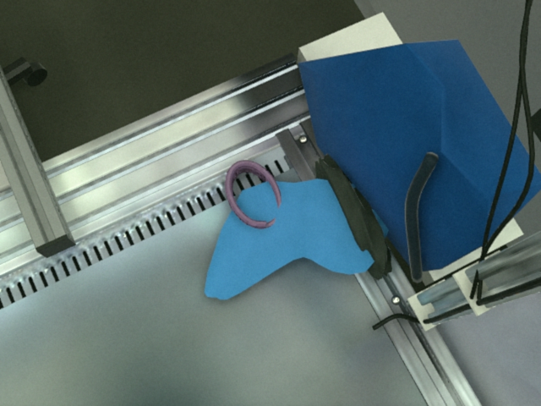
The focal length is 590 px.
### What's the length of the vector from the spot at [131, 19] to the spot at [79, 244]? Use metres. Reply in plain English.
Just about 1.082 metres.

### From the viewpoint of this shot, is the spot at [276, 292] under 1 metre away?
Yes.

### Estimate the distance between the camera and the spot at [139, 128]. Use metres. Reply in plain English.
The spot at [139, 128] sits about 0.612 metres away.

